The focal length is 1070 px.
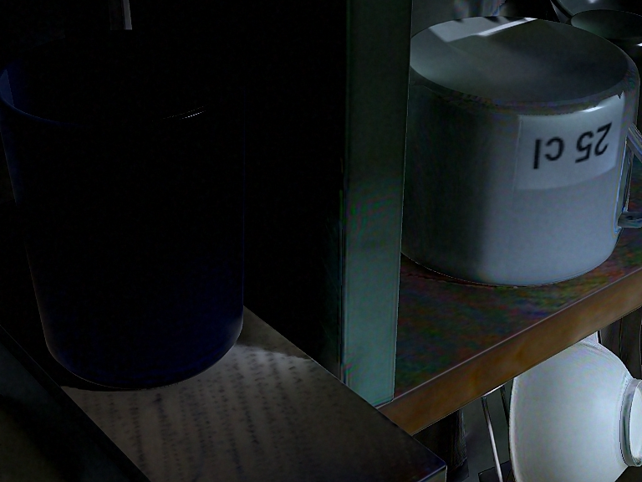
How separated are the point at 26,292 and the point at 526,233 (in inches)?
6.03

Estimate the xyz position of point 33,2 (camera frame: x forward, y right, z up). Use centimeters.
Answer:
(33.3, -8.9, 7.4)

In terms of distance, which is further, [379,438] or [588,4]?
[588,4]

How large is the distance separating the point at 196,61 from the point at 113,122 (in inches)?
1.19

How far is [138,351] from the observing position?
264 millimetres

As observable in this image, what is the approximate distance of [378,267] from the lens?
0.893 feet

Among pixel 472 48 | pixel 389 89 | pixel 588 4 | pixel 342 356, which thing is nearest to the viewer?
pixel 389 89

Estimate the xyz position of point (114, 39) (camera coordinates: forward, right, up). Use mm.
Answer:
(278, -54, 52)

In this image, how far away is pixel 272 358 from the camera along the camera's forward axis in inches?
11.22

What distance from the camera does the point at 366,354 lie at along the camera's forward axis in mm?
285

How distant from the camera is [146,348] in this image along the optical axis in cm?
26.4

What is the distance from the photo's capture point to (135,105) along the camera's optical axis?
28.8 centimetres

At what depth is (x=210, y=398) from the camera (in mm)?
271

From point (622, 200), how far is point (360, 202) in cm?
13.1

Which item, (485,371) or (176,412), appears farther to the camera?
(485,371)

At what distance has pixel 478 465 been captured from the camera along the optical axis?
0.66m

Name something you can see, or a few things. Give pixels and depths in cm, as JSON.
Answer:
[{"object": "blue tumbler", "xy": [137, 273], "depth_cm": 25.1}]
